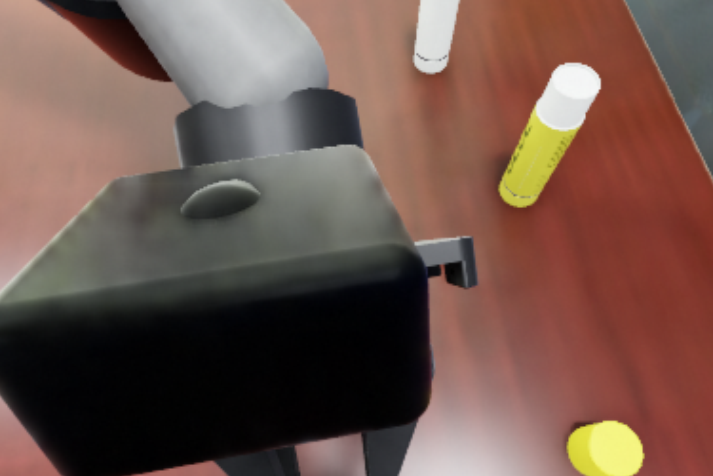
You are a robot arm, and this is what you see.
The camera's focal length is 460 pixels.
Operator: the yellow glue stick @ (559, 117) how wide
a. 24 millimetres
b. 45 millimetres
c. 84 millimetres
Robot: a. 24 millimetres
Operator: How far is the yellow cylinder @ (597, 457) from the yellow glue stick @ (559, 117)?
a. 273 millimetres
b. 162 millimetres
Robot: b. 162 millimetres
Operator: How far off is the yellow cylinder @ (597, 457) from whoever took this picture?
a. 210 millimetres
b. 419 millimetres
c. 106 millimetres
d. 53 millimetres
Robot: a. 210 millimetres
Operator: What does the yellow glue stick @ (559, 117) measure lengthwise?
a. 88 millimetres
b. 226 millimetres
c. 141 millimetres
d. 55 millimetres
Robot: a. 88 millimetres
